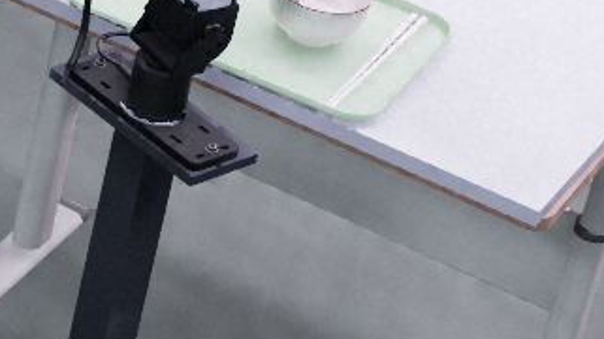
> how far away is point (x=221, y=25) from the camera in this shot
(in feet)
12.3 ft
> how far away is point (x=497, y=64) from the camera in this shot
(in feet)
13.3 ft
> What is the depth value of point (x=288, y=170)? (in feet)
14.8 ft
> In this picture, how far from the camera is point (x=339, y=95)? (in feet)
12.9 ft
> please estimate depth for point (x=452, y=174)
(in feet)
12.6 ft
